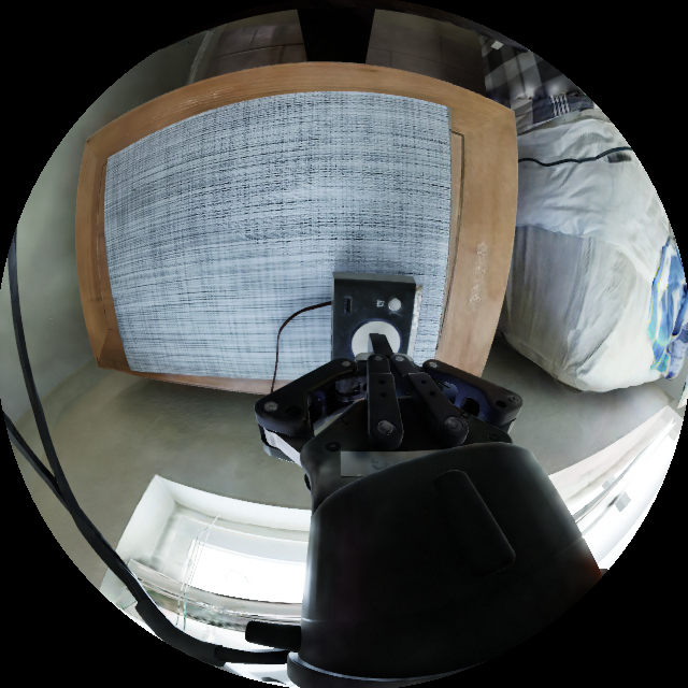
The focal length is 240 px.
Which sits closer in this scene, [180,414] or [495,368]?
[180,414]

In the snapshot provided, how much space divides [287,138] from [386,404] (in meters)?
0.255

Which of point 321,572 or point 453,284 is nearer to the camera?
point 321,572

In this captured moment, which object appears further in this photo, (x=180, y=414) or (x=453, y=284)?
(x=180, y=414)

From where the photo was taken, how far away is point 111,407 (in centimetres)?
29.0

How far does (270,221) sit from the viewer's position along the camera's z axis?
210 mm

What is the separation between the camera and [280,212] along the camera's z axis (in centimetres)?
20.7

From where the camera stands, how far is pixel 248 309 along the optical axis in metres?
0.244

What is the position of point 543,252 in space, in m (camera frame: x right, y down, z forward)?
(0.420, -0.194, 0.356)

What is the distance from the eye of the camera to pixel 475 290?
242mm

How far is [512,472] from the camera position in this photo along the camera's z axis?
0.034 m

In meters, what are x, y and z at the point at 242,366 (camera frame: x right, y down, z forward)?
(-0.122, 0.027, 0.271)

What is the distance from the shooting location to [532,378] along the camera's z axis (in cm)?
54.7

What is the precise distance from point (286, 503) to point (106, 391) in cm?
45.3

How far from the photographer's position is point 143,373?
0.278m

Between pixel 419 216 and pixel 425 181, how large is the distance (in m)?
0.040

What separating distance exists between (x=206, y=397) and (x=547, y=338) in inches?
26.30

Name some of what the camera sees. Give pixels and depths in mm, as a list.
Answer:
- grey placemat (219, 198): 195 mm
